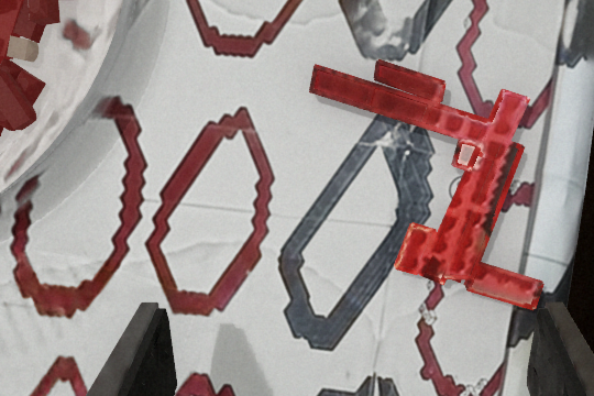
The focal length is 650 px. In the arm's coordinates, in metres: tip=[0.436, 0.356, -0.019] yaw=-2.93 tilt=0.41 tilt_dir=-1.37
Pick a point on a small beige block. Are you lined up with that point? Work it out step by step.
Small beige block: at (18, 46)
Spot straight below the gripper: (351, 320)
Error right in the image ≈ -0.090 m
Error up in the image ≈ 0.077 m
Image right, in the arm's axes = (cos(yaw), sin(yaw)) = (cos(-2.93), sin(-2.93)) = (-0.978, -0.210)
Image up, in the arm's axes = (-sin(yaw), cos(yaw)) = (0.210, -0.978)
Move = error right × image right + error up × image up = -0.090 × (-0.978, -0.210) + 0.077 × (0.210, -0.978) = (0.104, -0.056) m
New position = tip + move = (0.436, 0.356) + (0.104, -0.056) = (0.540, 0.300) m
Distance to move = √(0.104² + (-0.056)²) = 0.118 m
Lined up (within 0.02 m)? 0.118 ≥ 0.02, so no
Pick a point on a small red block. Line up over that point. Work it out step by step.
Small red block: at (17, 103)
Spot straight below the gripper: (351, 320)
Error right in the image ≈ -0.088 m
Error up in the image ≈ 0.061 m
Image right, in the arm's axes = (cos(yaw), sin(yaw)) = (cos(-2.93), sin(-2.93)) = (-0.978, -0.210)
Image up, in the arm's axes = (-sin(yaw), cos(yaw)) = (0.210, -0.978)
Move = error right × image right + error up × image up = -0.088 × (-0.978, -0.210) + 0.061 × (0.210, -0.978) = (0.099, -0.041) m
New position = tip + move = (0.436, 0.356) + (0.099, -0.041) = (0.535, 0.315) m
Distance to move = √(0.099² + (-0.041)²) = 0.107 m
Lined up before the move (within 0.02 m)? 0.107 ≥ 0.02, so no
